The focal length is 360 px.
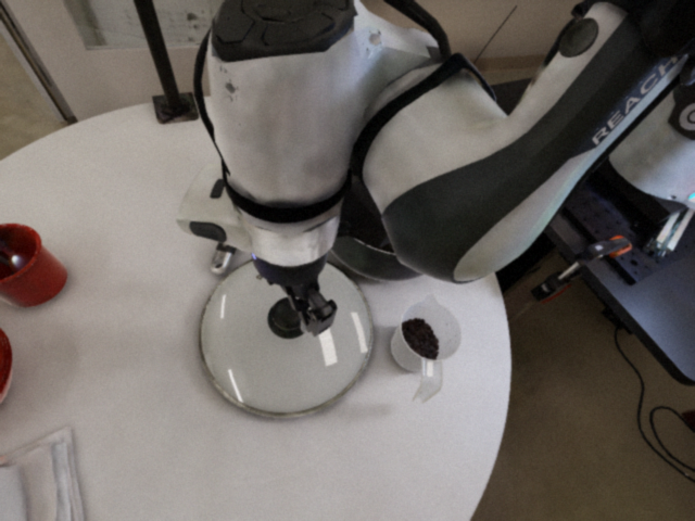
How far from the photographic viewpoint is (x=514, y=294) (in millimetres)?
1484

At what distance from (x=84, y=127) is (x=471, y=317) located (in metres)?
0.783

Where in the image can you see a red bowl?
[8, 377]

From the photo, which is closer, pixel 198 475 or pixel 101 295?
pixel 198 475

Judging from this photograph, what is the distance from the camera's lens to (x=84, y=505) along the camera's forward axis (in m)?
0.388

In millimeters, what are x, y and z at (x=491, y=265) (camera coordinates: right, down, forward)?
(80, 3, 198)

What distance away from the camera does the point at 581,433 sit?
4.024ft

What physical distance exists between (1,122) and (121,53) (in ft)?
2.180

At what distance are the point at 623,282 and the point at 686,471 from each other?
1.236 metres

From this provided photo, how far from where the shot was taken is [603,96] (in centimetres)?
14.1

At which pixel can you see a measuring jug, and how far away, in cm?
(449, 331), 49.4 cm

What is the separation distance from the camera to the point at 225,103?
7.05 inches

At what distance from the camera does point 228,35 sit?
0.534 ft

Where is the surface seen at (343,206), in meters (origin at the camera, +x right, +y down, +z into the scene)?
(-0.004, -0.050, 0.333)

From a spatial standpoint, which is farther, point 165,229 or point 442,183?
point 165,229

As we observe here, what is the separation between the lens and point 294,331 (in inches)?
19.01

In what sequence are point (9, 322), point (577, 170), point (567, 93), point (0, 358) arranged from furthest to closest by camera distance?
point (9, 322) > point (0, 358) > point (577, 170) > point (567, 93)

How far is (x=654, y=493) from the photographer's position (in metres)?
1.160

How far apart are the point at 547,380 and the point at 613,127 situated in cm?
140.5
